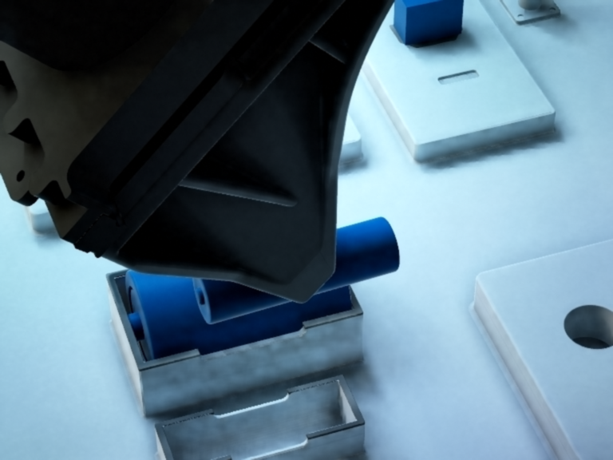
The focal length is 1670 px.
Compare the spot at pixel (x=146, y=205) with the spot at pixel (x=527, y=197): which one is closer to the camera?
spot at pixel (x=146, y=205)
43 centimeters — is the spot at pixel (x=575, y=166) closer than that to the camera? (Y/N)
N
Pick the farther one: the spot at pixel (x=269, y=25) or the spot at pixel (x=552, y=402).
spot at pixel (x=552, y=402)
